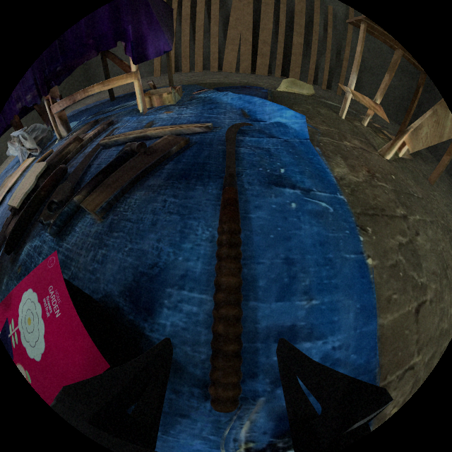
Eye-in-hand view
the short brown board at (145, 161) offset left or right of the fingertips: 17.7 cm to the left
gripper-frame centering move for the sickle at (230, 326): 0.5 cm to the right and 3.4 cm down
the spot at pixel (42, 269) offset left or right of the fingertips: 23.4 cm to the left
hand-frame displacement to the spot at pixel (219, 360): 0.6 cm to the left, 6.0 cm down and 3.3 cm forward
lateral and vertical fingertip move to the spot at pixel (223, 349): 0.2 cm to the left and 5.1 cm down
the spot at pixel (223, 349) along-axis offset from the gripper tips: 4.1 cm
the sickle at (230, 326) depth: 15.4 cm
